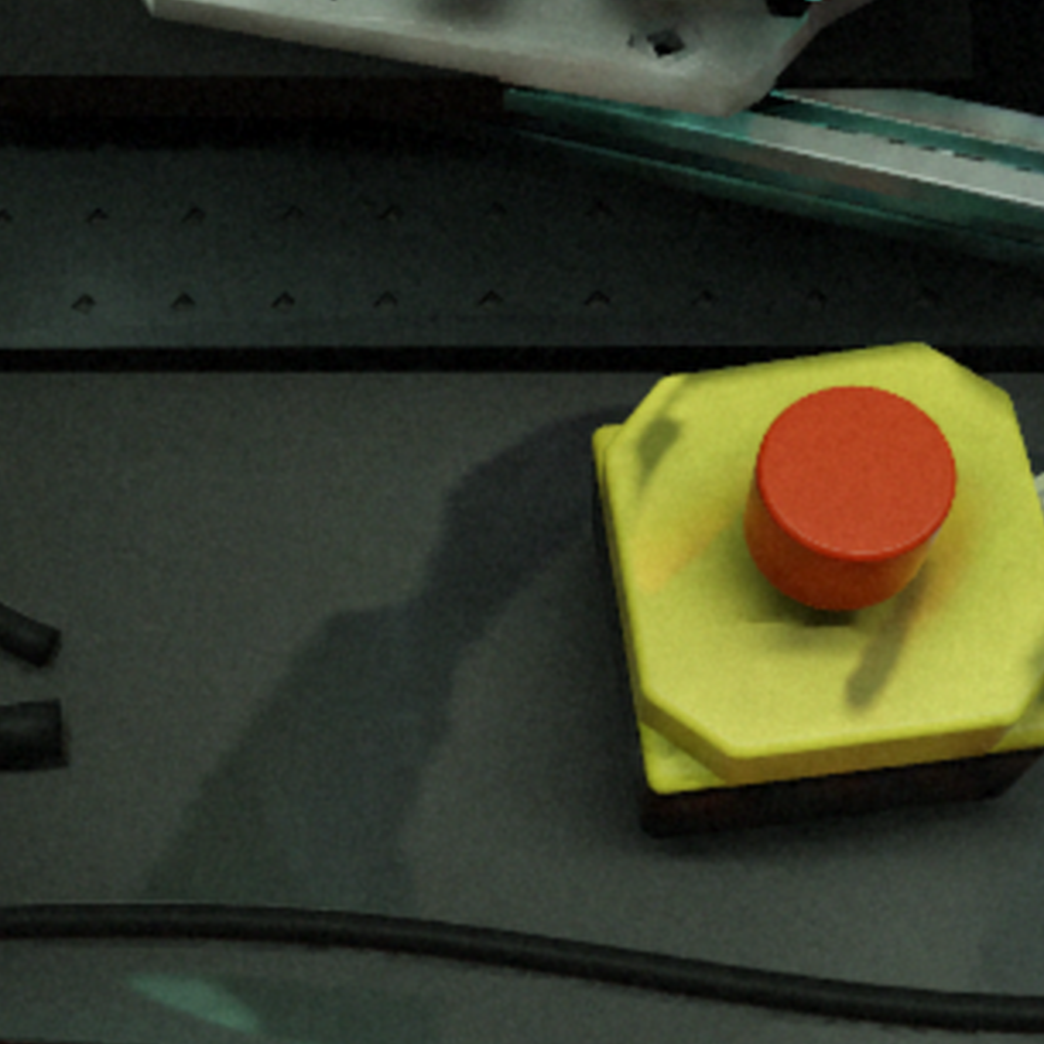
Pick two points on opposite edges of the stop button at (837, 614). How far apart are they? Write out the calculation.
Actual size ≈ 9.2 cm
Edge pixels: (801, 359), (866, 814)
Apparent size = √((866 - 801)² + (814 - 359)²) = 460 px
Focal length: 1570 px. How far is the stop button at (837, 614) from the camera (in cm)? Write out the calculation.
Distance from the camera = focal length · actual size / apparent size = 1570 · 9.2 / 460 = 31.4 cm
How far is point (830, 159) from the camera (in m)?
0.353
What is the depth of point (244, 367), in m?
0.389
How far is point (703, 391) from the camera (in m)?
0.304
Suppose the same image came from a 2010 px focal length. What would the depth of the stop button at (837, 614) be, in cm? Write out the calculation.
Distance from the camera = focal length · actual size / apparent size = 2010 · 9.2 / 460 = 40.2 cm
